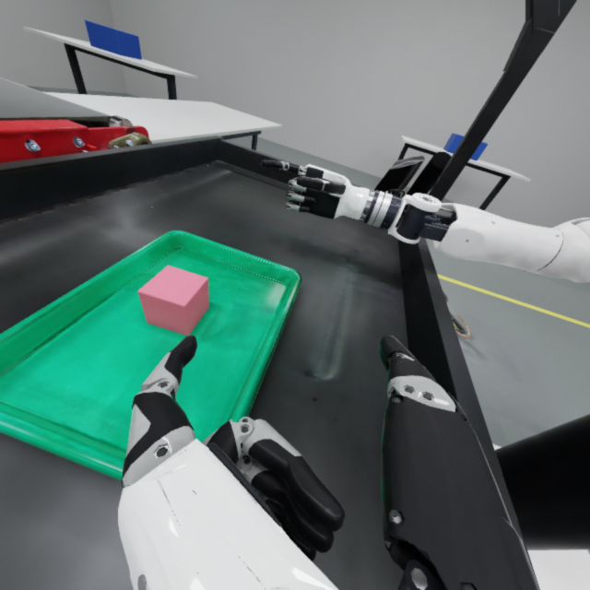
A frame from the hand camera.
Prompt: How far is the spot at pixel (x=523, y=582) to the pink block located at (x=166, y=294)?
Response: 311 millimeters.

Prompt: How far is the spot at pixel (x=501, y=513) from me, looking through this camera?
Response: 61 millimeters.

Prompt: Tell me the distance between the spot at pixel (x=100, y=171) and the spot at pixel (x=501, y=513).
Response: 725 millimeters.

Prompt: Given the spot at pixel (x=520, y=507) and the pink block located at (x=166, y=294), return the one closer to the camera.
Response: The pink block located at (x=166, y=294).

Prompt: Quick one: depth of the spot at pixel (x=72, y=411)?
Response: 224 millimeters.

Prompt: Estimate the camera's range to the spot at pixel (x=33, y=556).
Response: 162 millimeters.

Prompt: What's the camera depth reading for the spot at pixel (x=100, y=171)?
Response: 505 millimeters.

